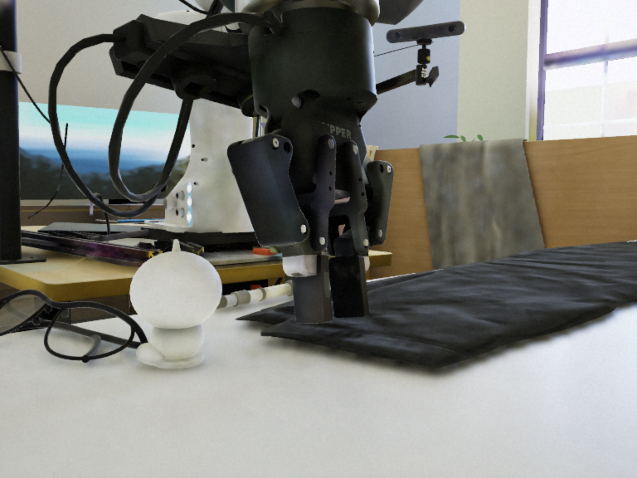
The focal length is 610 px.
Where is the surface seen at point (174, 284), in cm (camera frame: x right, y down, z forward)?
(-7.3, 2.3, 31.3)

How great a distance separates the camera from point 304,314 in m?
0.347

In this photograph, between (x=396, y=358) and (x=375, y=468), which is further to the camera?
(x=396, y=358)

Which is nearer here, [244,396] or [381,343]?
[244,396]

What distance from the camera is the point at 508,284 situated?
22.91 inches

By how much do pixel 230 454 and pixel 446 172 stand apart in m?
1.561

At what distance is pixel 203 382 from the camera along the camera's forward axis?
304 mm

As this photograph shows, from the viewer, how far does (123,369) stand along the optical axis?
1.069 feet

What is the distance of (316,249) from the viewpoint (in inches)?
13.36

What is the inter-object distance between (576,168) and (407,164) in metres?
0.504

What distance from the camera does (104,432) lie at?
0.241m

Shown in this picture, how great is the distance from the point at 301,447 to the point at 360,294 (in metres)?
0.155

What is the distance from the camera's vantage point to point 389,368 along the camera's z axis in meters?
0.330

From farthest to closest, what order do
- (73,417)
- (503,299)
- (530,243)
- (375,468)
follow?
(530,243) → (503,299) → (73,417) → (375,468)

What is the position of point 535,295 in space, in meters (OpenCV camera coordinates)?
(0.183, 0.048, 0.518)

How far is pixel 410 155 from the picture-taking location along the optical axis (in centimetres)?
181.1

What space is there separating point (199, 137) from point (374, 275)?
995 millimetres
